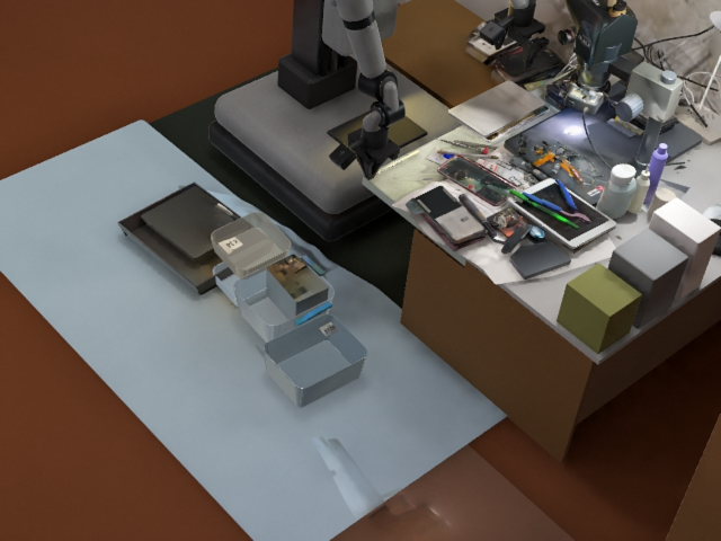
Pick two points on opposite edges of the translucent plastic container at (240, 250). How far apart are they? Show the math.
Physical size ≈ 15.7 cm
Edge pixels: (221, 257), (279, 228)
Size in pixels = √((279 - 221)² + (257 - 228)²) = 65 px
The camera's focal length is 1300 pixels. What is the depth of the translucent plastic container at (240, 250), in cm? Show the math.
Distance = focal length · physical size / size in pixels = 1300 · 15.7 / 65 = 314.0 cm
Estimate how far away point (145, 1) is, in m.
3.808
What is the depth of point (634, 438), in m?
2.780
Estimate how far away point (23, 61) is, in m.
3.553
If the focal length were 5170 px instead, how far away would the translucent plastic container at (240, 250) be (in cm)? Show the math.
Distance = focal length · physical size / size in pixels = 5170 · 15.7 / 65 = 1248.8 cm
